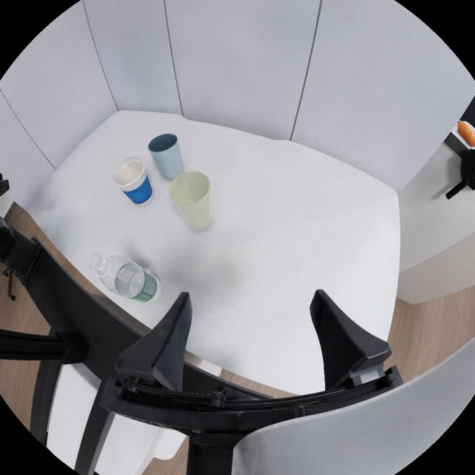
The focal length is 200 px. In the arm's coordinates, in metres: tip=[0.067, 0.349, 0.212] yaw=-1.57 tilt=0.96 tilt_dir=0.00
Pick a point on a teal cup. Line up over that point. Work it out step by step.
Teal cup: pixel (157, 147)
Going straight down, the gripper lands at: (243, 314)
Offset right in the picture ≈ -0.209 m
Offset up in the picture ≈ 0.362 m
Picture right, in the arm's axes = (cos(yaw), sin(yaw)) = (cos(-1.57), sin(-1.57)) = (0.001, -1.000)
Picture up, in the arm's axes = (-sin(yaw), cos(yaw)) = (1.000, 0.001)
Move = offset right · picture right + offset up · picture up = -0.209 · (0.001, -1.000) + 0.362 · (1.000, 0.001) = (0.362, 0.209) m
Target = tip + move = (0.067, 0.349) + (0.362, 0.209) = (0.429, 0.558) m
Length of the move = √(0.362² + 0.209²) = 0.418 m
Lined up before the move (within 0.02 m)? 0.418 ≥ 0.02, so no
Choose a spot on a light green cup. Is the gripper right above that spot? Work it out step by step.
Light green cup: pixel (191, 196)
Going straight down, the gripper lands at: (243, 314)
Offset right in the picture ≈ -0.104 m
Offset up in the picture ≈ 0.220 m
Picture right, in the arm's axes = (cos(yaw), sin(yaw)) = (cos(-1.57), sin(-1.57)) = (0.001, -1.000)
Picture up, in the arm's axes = (-sin(yaw), cos(yaw)) = (1.000, 0.001)
Move = offset right · picture right + offset up · picture up = -0.104 · (0.001, -1.000) + 0.220 · (1.000, 0.001) = (0.220, 0.104) m
Target = tip + move = (0.067, 0.349) + (0.220, 0.104) = (0.287, 0.453) m
Length of the move = √(0.220² + 0.104²) = 0.243 m
Lined up (within 0.02 m)? 0.243 ≥ 0.02, so no
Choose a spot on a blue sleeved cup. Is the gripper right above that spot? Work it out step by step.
Blue sleeved cup: pixel (138, 191)
Going straight down, the gripper lands at: (243, 314)
Offset right in the picture ≈ -0.230 m
Offset up in the picture ≈ 0.236 m
Picture right, in the arm's axes = (cos(yaw), sin(yaw)) = (cos(-1.57), sin(-1.57)) = (0.001, -1.000)
Picture up, in the arm's axes = (-sin(yaw), cos(yaw)) = (1.000, 0.001)
Move = offset right · picture right + offset up · picture up = -0.230 · (0.001, -1.000) + 0.236 · (1.000, 0.001) = (0.236, 0.230) m
Target = tip + move = (0.067, 0.349) + (0.236, 0.230) = (0.303, 0.579) m
Length of the move = √(0.236² + 0.230²) = 0.330 m
Lined up (within 0.02 m)? 0.330 ≥ 0.02, so no
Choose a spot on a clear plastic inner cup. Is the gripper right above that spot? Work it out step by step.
Clear plastic inner cup: pixel (128, 171)
Going straight down, the gripper lands at: (243, 314)
Offset right in the picture ≈ -0.268 m
Offset up in the picture ≈ 0.290 m
Picture right, in the arm's axes = (cos(yaw), sin(yaw)) = (cos(-1.57), sin(-1.57)) = (0.001, -1.000)
Picture up, in the arm's axes = (-sin(yaw), cos(yaw)) = (1.000, 0.001)
Move = offset right · picture right + offset up · picture up = -0.268 · (0.001, -1.000) + 0.290 · (1.000, 0.001) = (0.290, 0.268) m
Target = tip + move = (0.067, 0.349) + (0.290, 0.268) = (0.357, 0.617) m
Length of the move = √(0.290² + 0.268²) = 0.395 m
Lined up (within 0.02 m)? 0.395 ≥ 0.02, so no
